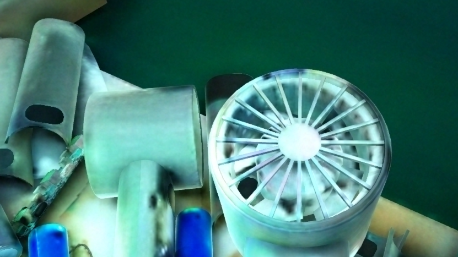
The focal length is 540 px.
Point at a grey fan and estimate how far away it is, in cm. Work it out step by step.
Position in the image: (305, 156)
Opposite edges: (224, 215), (373, 215)
Span in the image = 373 - 224 = 149 px
True span ≈ 4.6 cm
Distance = focal length * true span / span in the image = 540 * 4.6 / 149 = 16.7 cm
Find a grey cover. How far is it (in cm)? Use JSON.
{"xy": [38, 95], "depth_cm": 31.0}
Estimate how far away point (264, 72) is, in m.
0.374
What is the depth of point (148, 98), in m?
0.274
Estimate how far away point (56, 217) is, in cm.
28.9
